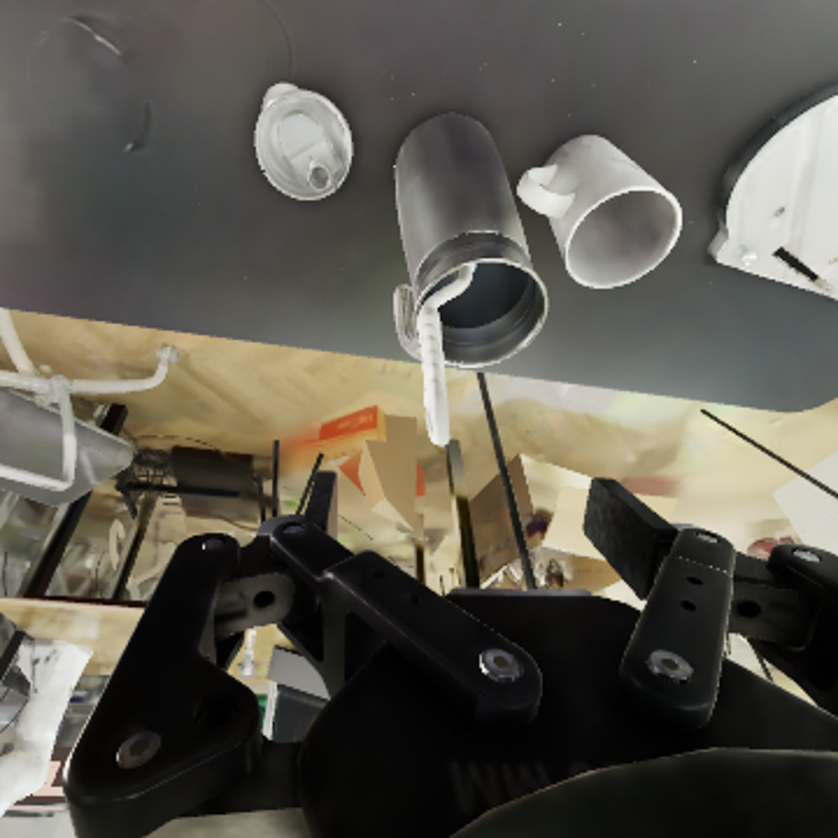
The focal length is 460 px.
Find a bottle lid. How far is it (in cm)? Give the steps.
Pixel: (296, 143)
Endpoints: (256, 141), (350, 141)
Apparent size = 350 − 256 = 94 px
Physical size ≈ 8.5 cm
Distance from the camera = focal length × physical size / apparent size = 460 × 8.5 / 94 = 41.6 cm
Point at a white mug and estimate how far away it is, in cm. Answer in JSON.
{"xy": [608, 236], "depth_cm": 42.2}
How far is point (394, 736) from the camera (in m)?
0.063
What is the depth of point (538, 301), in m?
0.289
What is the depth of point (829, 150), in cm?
40.4
